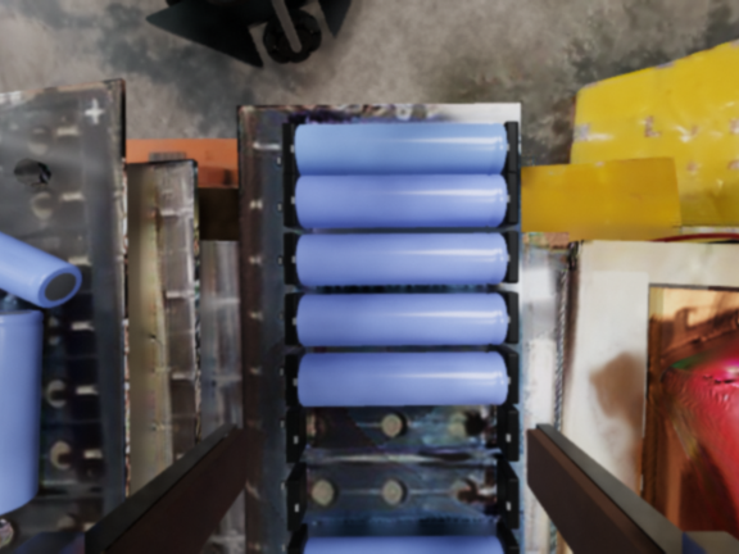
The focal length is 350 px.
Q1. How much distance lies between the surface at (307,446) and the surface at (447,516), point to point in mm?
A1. 58 millimetres

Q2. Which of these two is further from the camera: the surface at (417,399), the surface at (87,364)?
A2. the surface at (87,364)

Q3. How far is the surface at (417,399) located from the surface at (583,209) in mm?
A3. 440 millimetres

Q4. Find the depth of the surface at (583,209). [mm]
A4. 441 millimetres

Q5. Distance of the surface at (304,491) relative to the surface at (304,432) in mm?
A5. 21 millimetres

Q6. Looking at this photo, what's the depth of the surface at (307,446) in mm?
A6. 132 millimetres

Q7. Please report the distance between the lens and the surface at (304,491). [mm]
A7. 128 millimetres

